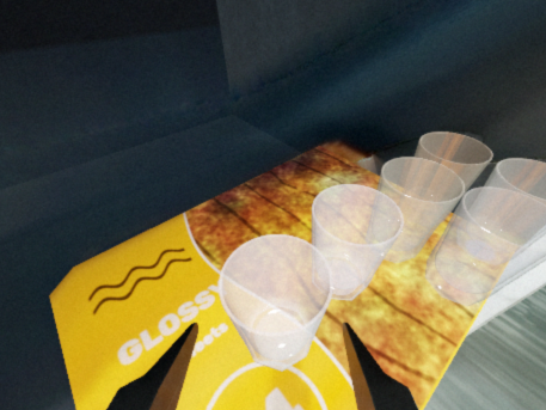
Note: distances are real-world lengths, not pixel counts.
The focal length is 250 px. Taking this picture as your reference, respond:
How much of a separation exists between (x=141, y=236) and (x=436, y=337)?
0.789 feet

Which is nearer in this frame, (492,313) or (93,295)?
(93,295)

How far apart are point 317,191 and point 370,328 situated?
5.65 inches

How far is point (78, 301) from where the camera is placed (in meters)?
0.183

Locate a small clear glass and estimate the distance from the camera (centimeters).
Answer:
[344, 233], 18.2 centimeters

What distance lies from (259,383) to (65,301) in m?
0.160

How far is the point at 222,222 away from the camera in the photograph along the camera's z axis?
0.763 feet

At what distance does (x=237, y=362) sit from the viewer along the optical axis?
145 mm

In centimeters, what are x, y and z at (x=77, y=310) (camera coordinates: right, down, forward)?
(-13.9, 7.5, 18.0)

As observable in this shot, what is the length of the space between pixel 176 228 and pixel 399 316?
19.5 centimetres

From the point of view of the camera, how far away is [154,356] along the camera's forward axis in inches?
5.89

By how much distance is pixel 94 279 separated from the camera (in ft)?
0.633

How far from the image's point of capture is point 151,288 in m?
0.185

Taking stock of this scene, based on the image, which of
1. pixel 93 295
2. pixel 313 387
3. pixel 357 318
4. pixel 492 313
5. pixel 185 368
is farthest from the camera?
pixel 492 313

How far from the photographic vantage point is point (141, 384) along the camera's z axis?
76mm

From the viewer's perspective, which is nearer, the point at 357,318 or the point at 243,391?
the point at 243,391

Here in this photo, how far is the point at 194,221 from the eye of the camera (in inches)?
9.26

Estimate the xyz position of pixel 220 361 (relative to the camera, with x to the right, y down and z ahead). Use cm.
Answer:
(-3.1, 9.4, 14.6)
